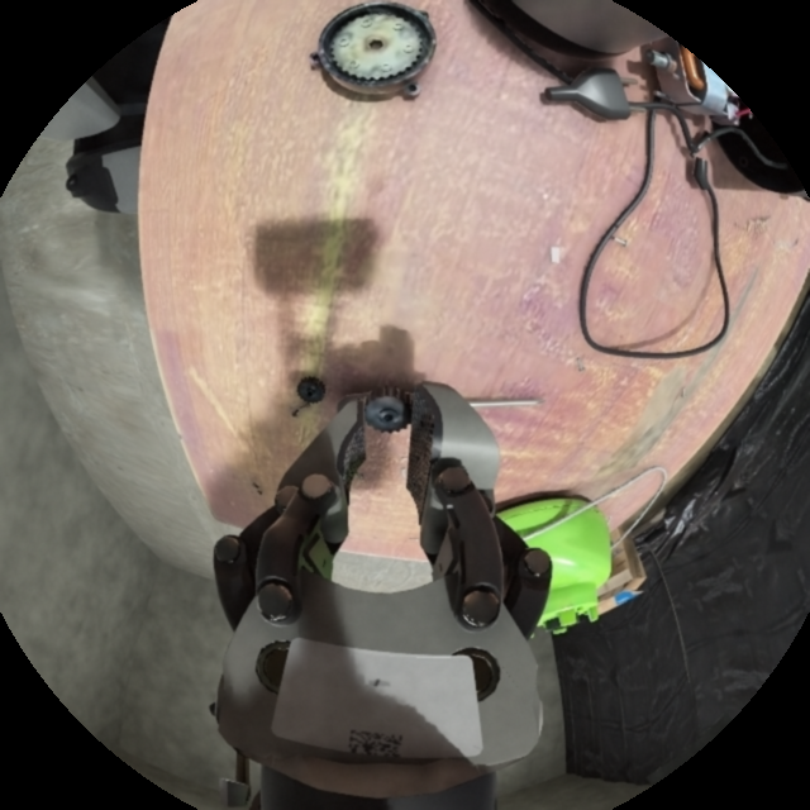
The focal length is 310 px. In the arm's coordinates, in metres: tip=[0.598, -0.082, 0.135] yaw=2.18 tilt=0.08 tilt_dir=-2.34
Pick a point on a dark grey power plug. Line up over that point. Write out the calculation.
Dark grey power plug: pixel (565, 93)
Spot straight below the gripper: (394, 321)
Error right in the picture ≈ 0.082 m
Error up in the picture ≈ 0.154 m
Picture right, in the arm's axes = (cos(yaw), sin(yaw)) = (cos(2.18), sin(2.18)) = (-0.572, 0.820)
Picture up, in the arm's axes = (-sin(yaw), cos(yaw)) = (-0.820, -0.572)
Move = error right × picture right + error up × picture up = 0.082 × (-0.572, 0.820) + 0.154 × (-0.820, -0.572) = (-0.173, -0.021) m
Target = tip + move = (0.598, -0.082) + (-0.173, -0.021) = (0.425, -0.103) m
Length of the move = √((-0.173)² + (-0.021)²) = 0.174 m
Lined up before the move (within 0.02 m)? 0.174 ≥ 0.02, so no
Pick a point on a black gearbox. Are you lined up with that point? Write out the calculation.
Black gearbox: pixel (398, 58)
Spot straight below the gripper: (394, 321)
Error right in the picture ≈ -0.004 m
Error up in the picture ≈ 0.155 m
Picture right, in the arm's axes = (cos(yaw), sin(yaw)) = (cos(2.18), sin(2.18)) = (-0.572, 0.820)
Picture up, in the arm's axes = (-sin(yaw), cos(yaw)) = (-0.820, -0.572)
Move = error right × picture right + error up × picture up = -0.004 × (-0.572, 0.820) + 0.155 × (-0.820, -0.572) = (-0.125, -0.092) m
Target = tip + move = (0.598, -0.082) + (-0.125, -0.092) = (0.473, -0.174) m
Length of the move = √((-0.125)² + (-0.092)²) = 0.155 m
Lined up (within 0.02 m)? 0.155 ≥ 0.02, so no
